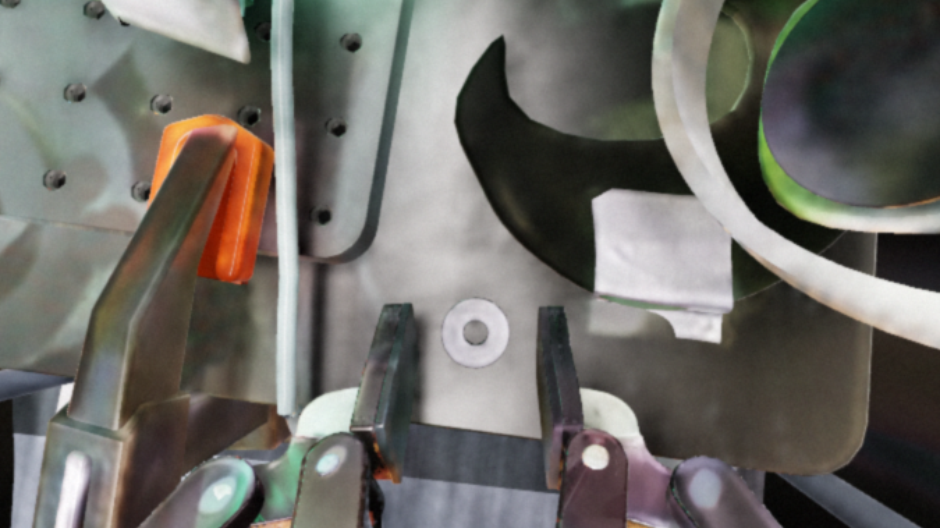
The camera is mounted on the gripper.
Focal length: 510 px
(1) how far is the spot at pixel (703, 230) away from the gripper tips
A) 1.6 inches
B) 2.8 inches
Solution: B) 2.8 inches
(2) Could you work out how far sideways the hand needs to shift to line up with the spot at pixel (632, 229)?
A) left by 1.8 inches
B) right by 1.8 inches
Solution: B) right by 1.8 inches
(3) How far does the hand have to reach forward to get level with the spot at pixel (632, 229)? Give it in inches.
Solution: 0.8 inches
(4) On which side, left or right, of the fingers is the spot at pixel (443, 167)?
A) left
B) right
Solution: A) left
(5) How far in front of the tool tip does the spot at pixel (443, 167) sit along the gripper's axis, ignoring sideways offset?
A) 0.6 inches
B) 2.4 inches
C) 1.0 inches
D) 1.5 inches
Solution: D) 1.5 inches
